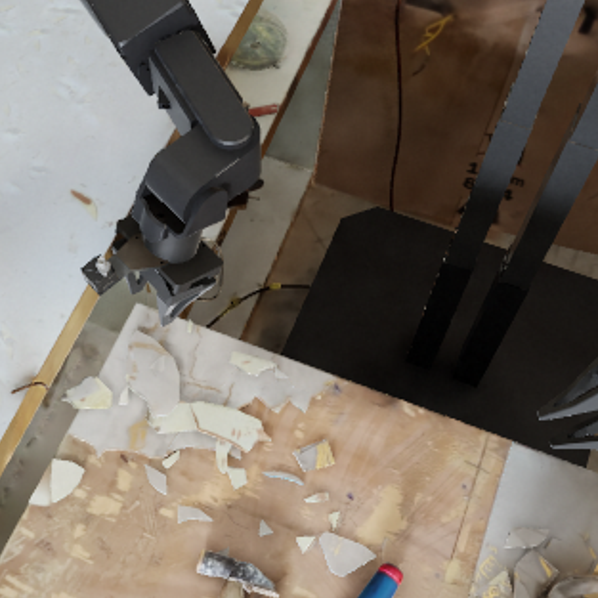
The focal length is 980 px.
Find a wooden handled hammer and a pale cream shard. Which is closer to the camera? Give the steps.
Wooden handled hammer: pixel (235, 572), depth ≈ 99.5 cm
Pale cream shard: pixel (83, 398), depth ≈ 111.7 cm
Depths: 99.5 < 111.7
Answer: wooden handled hammer
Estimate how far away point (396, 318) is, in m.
1.975
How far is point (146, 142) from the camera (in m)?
1.127
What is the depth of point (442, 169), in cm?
227.7
